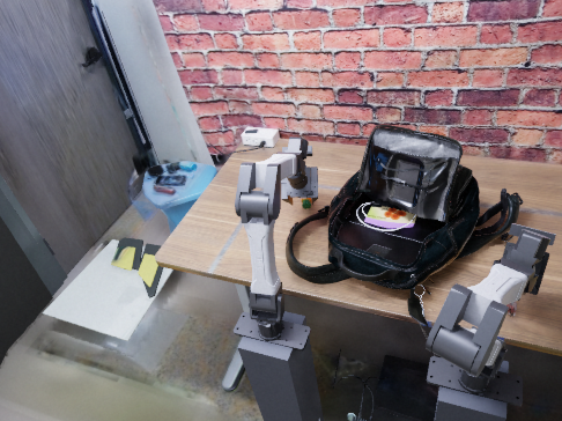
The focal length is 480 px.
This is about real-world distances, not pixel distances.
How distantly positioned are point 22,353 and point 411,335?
1.92m

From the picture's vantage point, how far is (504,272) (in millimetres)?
914

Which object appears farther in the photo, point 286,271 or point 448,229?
point 286,271

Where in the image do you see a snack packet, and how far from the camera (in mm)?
(375, 213), 1437 mm

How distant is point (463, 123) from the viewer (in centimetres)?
164.3

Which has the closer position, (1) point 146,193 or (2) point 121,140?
(1) point 146,193

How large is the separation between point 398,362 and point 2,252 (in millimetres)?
1917

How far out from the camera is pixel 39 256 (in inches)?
100.76

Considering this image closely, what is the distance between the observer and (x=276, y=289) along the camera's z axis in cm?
117.0

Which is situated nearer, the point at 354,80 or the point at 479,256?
the point at 479,256

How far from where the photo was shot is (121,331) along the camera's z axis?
221.2cm

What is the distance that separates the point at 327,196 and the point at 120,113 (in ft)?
6.22

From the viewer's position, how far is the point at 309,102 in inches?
70.51

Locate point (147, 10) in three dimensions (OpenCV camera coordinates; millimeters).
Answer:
(-733, -1095, 2637)

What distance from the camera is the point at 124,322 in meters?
2.25

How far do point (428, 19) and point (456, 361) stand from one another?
3.545ft

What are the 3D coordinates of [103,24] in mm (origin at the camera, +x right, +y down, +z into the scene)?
(-1023, -1069, 2767)

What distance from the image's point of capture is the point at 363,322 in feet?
7.44

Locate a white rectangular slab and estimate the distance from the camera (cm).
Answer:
(113,294), 239.3 cm

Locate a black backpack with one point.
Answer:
(408, 183)

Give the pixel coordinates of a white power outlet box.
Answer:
[267, 135]
